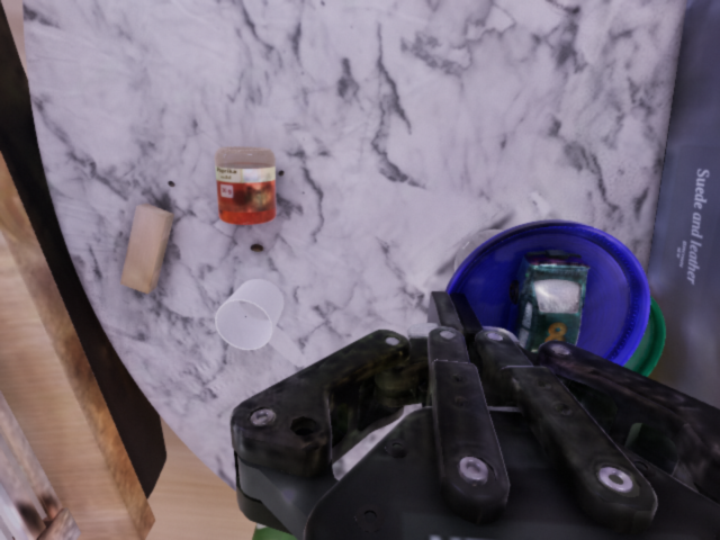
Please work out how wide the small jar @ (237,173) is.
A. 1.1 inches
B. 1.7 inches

B.

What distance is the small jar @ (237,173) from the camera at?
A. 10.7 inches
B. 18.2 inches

A.

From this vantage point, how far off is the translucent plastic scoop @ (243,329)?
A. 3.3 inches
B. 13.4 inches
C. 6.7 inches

B.

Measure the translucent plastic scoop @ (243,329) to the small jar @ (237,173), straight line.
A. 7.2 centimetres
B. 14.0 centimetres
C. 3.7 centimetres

B.

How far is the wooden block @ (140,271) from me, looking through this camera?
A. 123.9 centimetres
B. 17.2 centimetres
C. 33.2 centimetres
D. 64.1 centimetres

C.

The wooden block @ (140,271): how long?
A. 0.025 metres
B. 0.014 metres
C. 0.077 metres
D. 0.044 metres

C.

